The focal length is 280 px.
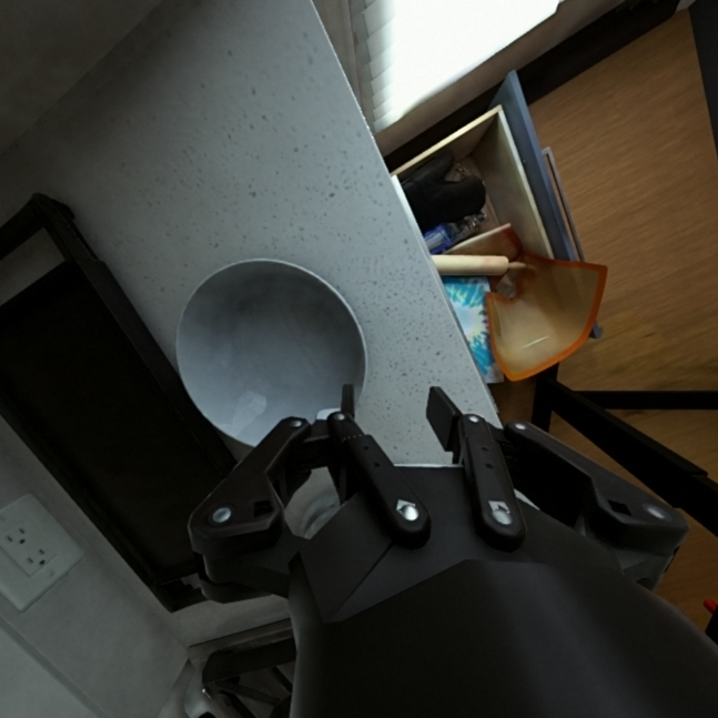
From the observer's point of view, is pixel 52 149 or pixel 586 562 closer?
pixel 586 562

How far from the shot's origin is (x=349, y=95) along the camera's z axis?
0.252 meters

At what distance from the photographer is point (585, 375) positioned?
1181 millimetres

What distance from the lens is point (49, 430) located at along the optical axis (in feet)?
1.138

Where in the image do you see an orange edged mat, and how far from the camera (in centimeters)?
[544,307], 89.3 centimeters

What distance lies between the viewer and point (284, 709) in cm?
37.7

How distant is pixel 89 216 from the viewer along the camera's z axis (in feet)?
0.973

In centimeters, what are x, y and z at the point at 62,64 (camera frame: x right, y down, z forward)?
(-26.2, -25.9, 24.9)

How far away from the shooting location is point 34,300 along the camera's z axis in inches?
11.93

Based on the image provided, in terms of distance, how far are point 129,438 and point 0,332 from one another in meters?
0.186

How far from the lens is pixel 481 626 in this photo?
34 millimetres

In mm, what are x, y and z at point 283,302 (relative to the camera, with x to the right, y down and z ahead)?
(-82, -60, 299)

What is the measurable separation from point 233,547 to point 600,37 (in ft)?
5.019

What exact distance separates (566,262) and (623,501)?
2.815ft

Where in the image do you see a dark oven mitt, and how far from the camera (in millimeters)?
[463,198], 798 millimeters

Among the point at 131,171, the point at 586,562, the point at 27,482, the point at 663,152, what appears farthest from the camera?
the point at 663,152

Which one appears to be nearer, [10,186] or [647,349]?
[10,186]

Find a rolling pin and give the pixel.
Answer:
[499,269]

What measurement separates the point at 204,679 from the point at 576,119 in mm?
1729

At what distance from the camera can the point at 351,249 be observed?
0.283 metres

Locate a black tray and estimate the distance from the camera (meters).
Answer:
(102, 401), 0.330 meters
